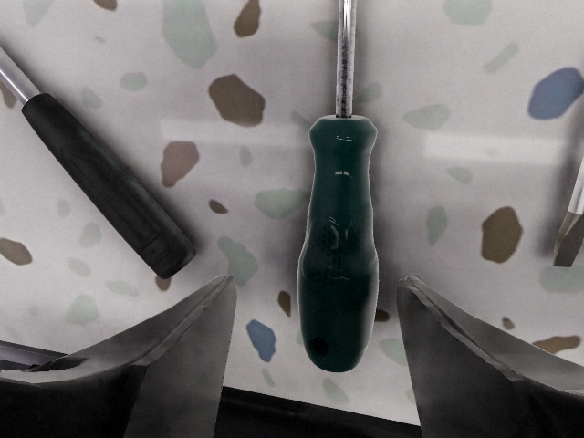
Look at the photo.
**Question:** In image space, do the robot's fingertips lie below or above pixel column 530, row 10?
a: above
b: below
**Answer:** b

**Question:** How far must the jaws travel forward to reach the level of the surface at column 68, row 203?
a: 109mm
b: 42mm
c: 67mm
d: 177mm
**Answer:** b

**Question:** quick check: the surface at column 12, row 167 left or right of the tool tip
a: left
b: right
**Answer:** a

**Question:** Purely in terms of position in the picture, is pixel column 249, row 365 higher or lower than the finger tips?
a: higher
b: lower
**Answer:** b

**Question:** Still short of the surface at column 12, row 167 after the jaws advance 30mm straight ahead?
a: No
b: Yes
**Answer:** b

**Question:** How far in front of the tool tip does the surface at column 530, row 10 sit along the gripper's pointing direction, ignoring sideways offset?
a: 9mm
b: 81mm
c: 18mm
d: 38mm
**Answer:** d

